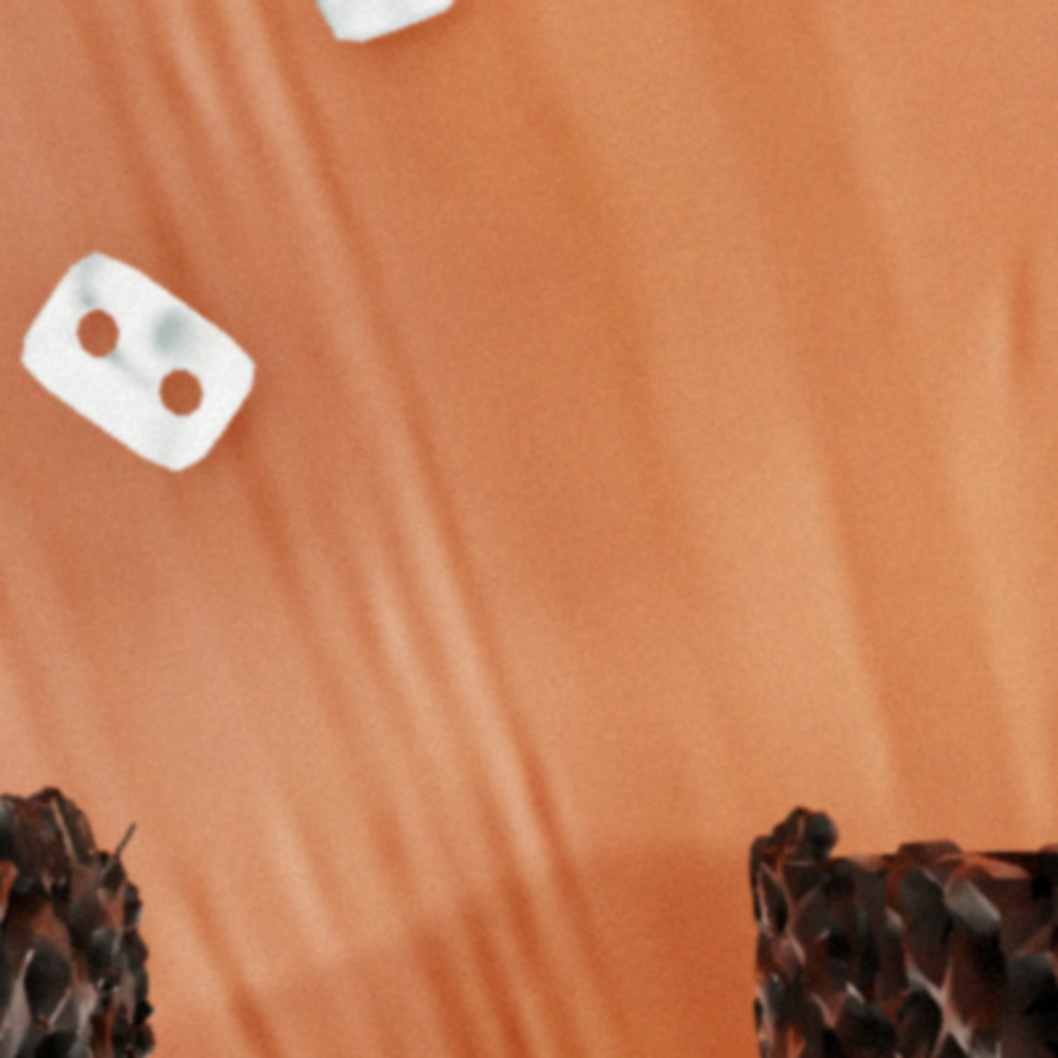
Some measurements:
(1) What's the depth to the loose white component at pixel (80, 379)?
Solution: About 12.1 cm from the camera.
(2) Looking at the loose white component at pixel (80, 379), how wide is it?
Solution: It measures about 1.3 cm.
(3) How much does the loose white component at pixel (80, 379) measure along its longest side?
Solution: Estimated 1.8 cm.
